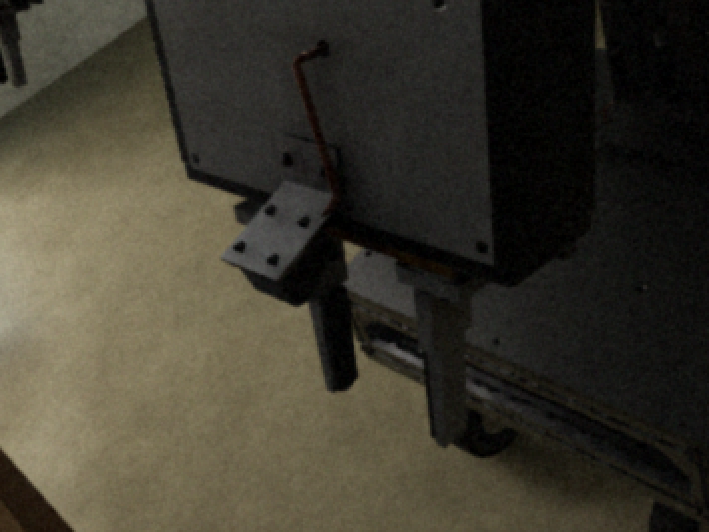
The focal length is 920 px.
Q1. I need the depth offset of the spot at pixel (381, 267) relative to the spot at pixel (341, 16), please. (Unit: centimeters) A rough figure will do. Say it as you would aloud.
A1. Eighty-five centimetres.

Q2. I need the depth offset of the spot at pixel (622, 142) relative to the spot at pixel (554, 24), please. (Unit: centimeters) A rough figure will do. Say it as you would aloud.
A2. Eighty-seven centimetres.

Q3. I need the depth offset of the spot at pixel (666, 425) relative to the spot at pixel (363, 72), please. (Unit: centimeters) A rough figure will do. Say it as you would aloud.
A3. Fifty-six centimetres.

